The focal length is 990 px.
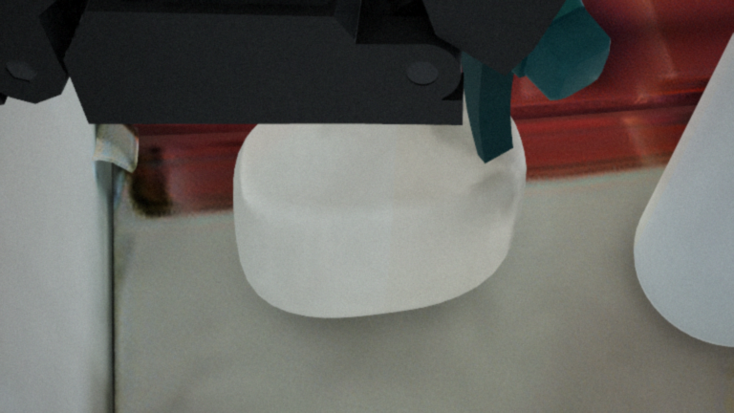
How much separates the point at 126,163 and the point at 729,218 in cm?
23.8

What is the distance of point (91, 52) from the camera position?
0.124 metres

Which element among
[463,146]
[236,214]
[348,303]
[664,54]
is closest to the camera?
[463,146]

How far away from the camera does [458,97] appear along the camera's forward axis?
0.125m

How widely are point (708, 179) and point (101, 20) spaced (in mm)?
249

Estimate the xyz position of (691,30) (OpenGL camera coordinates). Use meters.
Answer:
(0.152, 0.082, -0.461)

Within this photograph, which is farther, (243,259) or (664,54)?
(664,54)

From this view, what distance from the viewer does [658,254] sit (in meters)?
0.378

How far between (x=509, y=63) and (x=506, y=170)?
202 millimetres

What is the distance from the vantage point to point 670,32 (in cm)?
46.0

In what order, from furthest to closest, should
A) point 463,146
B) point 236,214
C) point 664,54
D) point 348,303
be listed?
1. point 664,54
2. point 348,303
3. point 236,214
4. point 463,146

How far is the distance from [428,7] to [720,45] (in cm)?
37.9

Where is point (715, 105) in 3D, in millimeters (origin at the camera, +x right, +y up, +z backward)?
(109, 32, -309)

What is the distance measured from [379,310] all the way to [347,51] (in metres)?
0.270

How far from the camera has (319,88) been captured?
0.125 metres

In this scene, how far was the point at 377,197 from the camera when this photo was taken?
31.1cm

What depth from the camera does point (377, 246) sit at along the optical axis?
1.102ft

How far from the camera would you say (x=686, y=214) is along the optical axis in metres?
0.345

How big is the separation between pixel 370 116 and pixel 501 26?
22 mm

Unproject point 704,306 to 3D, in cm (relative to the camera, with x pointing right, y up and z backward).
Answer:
(12.7, -3.7, -36.9)

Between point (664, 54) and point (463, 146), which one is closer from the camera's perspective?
point (463, 146)

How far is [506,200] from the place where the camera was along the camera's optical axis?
333 millimetres

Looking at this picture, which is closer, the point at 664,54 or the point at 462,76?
the point at 462,76
